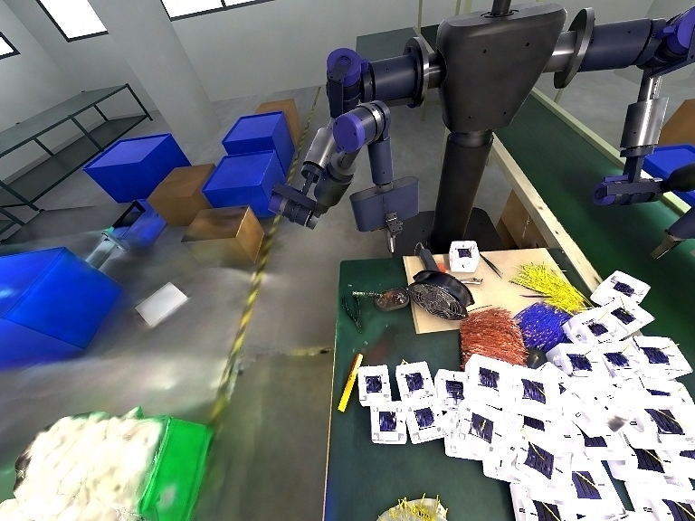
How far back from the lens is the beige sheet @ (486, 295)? The depth is 793 millimeters.
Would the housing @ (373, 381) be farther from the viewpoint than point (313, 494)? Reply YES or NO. NO
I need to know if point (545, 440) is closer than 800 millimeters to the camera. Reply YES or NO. YES
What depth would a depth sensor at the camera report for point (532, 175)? That's 1164 millimeters.
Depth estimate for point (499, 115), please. Looks like 774 millimeters.
